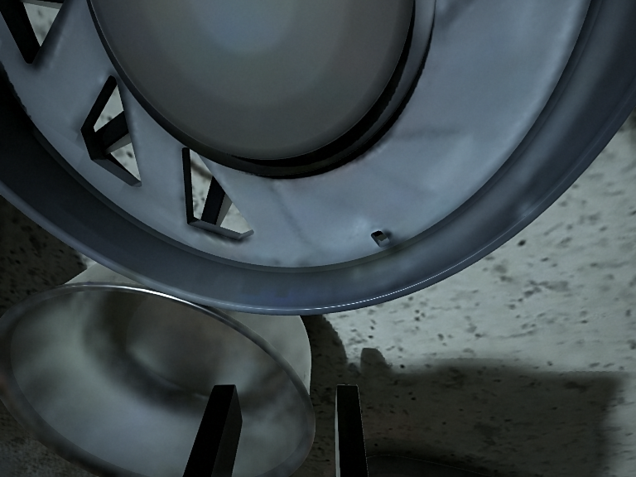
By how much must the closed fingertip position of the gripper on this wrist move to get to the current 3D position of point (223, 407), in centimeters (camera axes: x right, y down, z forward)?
(-1.8, -0.5, -1.3)

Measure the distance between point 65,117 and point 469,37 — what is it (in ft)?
0.22

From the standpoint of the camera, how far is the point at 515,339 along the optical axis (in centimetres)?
13.4

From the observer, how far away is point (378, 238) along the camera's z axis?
2.51 inches

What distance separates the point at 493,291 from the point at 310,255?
9.7cm

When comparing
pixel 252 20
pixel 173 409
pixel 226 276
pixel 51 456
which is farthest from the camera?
pixel 51 456

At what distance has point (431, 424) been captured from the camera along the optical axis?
0.16 metres

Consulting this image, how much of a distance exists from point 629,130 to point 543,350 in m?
0.09

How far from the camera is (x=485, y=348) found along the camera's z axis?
13.7cm

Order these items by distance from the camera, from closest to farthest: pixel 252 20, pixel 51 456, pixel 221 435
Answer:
pixel 252 20 < pixel 221 435 < pixel 51 456

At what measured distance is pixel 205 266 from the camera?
0.06 m

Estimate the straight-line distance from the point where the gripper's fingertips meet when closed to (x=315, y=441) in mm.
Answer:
96

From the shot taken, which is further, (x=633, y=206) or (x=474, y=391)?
(x=474, y=391)

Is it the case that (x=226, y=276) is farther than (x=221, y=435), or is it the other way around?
(x=221, y=435)

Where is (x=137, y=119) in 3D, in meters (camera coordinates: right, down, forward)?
(-0.031, -0.020, 0.051)

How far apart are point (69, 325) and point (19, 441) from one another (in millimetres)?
152

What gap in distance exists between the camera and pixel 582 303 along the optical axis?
12.3 cm

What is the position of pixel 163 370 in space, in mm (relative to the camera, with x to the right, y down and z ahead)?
(-80, 68, 157)

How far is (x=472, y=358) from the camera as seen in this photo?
5.53 inches

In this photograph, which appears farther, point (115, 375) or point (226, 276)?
point (115, 375)

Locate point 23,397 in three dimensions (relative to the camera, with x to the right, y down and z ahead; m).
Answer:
(-0.109, 0.059, 0.112)

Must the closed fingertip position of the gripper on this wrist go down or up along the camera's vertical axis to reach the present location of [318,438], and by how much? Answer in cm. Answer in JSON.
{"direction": "down", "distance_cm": 6.0}

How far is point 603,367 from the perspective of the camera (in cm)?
13.7

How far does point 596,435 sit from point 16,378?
0.26 metres

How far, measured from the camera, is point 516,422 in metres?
0.16

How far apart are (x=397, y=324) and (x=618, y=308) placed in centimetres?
8.8

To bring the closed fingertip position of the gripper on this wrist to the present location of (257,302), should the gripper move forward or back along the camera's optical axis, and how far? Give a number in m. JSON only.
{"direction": "back", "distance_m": 0.050}
